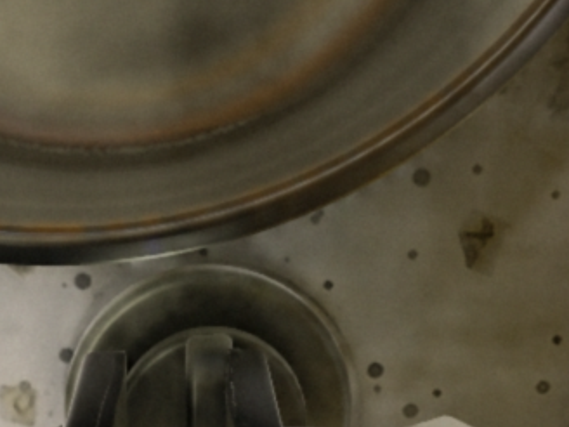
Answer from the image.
How much distance separates the camera from the surface at (0, 356)?
Answer:
18.0 centimeters
What's the range from the camera to the surface at (103, 193)?
Answer:
12.0 centimeters
If I'm looking through this camera, how far away is the surface at (342, 276)?
Answer:
18.4 centimeters
Could you estimate how far the surface at (549, 179) is from the camera?
Answer:
18.6 centimeters
distance camera the surface at (39, 285)
Answer:
17.9 centimeters
